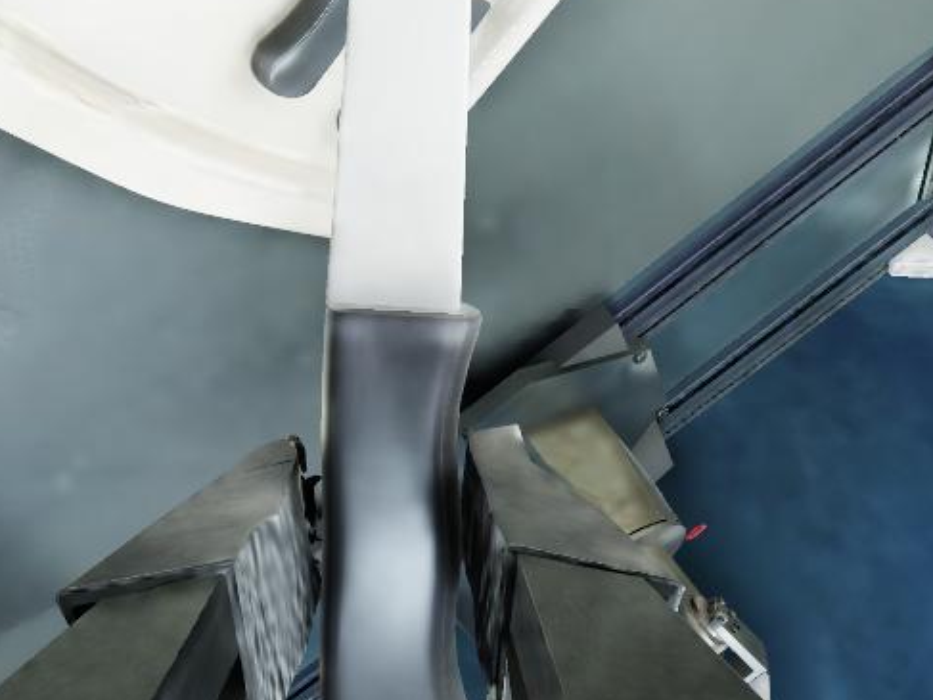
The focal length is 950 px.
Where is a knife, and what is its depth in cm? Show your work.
Pixel: (376, 420)
Endpoints: (323, 345), (473, 347)
Size in pixels = √((473 - 323)² + (347 - 345)²) = 150 px
True size ≈ 1.4 cm
Depth = focal length × true size / size in pixels = 950 × 1.4 / 150 = 8.9 cm
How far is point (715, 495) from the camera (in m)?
0.659
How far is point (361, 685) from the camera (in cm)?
9.8
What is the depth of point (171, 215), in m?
0.280
